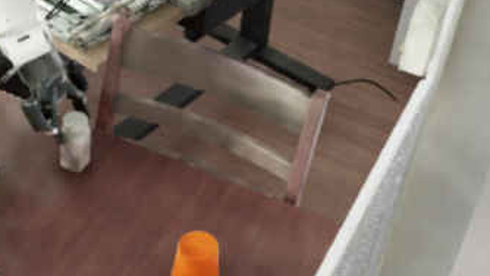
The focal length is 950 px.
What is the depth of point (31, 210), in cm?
159.3
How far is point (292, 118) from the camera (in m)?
1.675
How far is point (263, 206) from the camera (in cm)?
167.2
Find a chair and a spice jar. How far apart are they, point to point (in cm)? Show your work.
Chair: at (245, 93), depth: about 170.7 cm
Spice jar: at (77, 159), depth: about 165.0 cm
Offset in the image plane: about 31.4 cm
Depth offset = 170.7 - 165.0 = 5.7 cm
Straight-line distance = sqrt(offset in the image plane^2 + depth offset^2) = sqrt(31.4^2 + 5.7^2) = 31.9 cm
